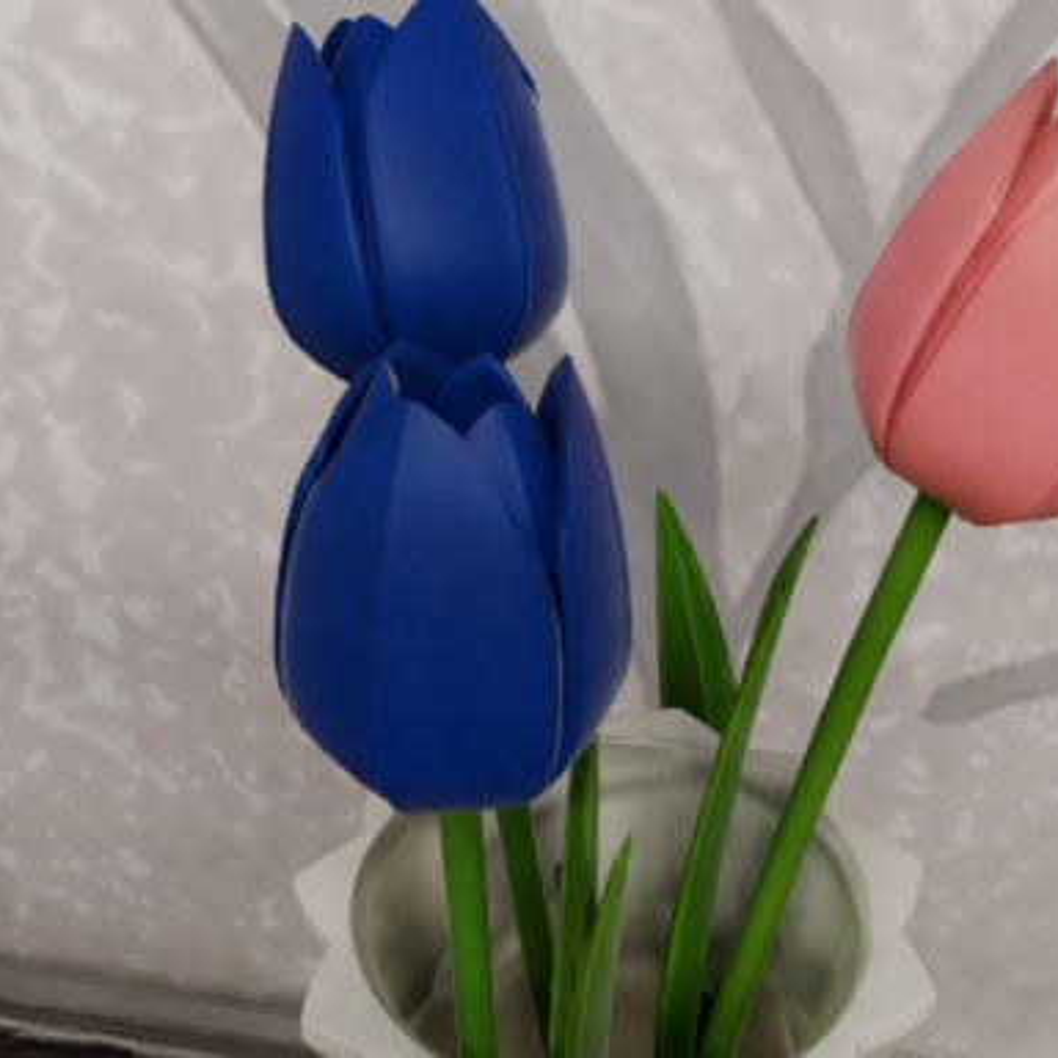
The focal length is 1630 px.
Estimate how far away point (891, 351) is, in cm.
15.8
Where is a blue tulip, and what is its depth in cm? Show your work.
Position in the image: (389, 128)
Edges: (262, 206), (556, 170)
Apparent size = √((556 - 262)² + (206 - 170)²) = 296 px
Physical size ≈ 3.3 cm
Distance = focal length · physical size / apparent size = 1630 · 3.3 / 296 = 18.2 cm
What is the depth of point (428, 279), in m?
0.172
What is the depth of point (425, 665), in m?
0.141
